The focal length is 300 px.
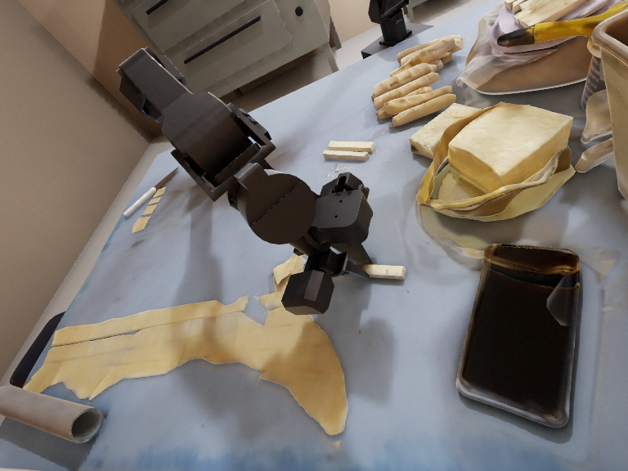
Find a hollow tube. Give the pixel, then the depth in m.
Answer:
[75,428], 0.468 m

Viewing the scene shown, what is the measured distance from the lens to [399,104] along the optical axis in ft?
1.80

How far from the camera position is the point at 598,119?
0.34 metres

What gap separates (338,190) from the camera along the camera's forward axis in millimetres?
320

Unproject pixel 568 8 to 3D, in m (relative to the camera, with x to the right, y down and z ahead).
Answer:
(0.327, -0.292, 0.380)

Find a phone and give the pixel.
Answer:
(532,385)

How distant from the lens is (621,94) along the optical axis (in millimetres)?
245

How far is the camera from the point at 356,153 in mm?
559

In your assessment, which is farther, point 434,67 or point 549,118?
point 434,67

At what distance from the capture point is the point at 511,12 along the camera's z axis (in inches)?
17.81

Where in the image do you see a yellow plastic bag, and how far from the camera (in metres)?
(440, 193), 0.432 metres

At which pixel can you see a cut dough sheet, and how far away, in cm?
[320, 395], 34.1 cm

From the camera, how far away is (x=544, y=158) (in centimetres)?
36.7

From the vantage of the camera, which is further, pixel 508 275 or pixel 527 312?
pixel 508 275

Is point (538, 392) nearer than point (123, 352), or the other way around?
point (538, 392)

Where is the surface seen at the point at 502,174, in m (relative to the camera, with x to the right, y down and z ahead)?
(0.223, -0.072, 0.350)

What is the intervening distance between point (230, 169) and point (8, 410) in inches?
24.68

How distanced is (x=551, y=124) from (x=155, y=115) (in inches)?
21.23

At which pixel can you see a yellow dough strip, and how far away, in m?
[97, 329], 0.611 m

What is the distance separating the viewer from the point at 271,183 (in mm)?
227

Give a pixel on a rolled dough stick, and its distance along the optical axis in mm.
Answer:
(405, 88), 565 mm

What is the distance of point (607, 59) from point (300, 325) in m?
0.41

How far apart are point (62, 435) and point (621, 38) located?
78.9cm
